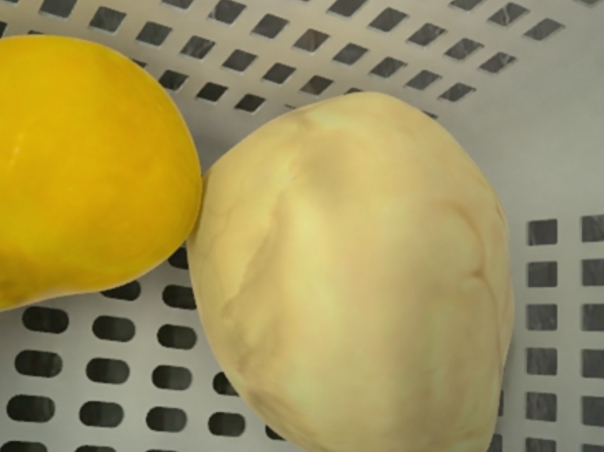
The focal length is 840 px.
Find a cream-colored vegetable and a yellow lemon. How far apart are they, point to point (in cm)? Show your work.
Cream-colored vegetable: pixel (363, 301), depth: about 14.9 cm
Yellow lemon: pixel (47, 210), depth: about 14.2 cm
Difference across the image: about 5.7 cm
Depth difference = 14.9 - 14.2 = 0.7 cm
Distance = sqrt(difference across the image^2 + depth difference^2) = sqrt(5.7^2 + 0.7^2) = 5.7 cm
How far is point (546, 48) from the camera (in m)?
0.18
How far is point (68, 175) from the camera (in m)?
0.14
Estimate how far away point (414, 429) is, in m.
0.16
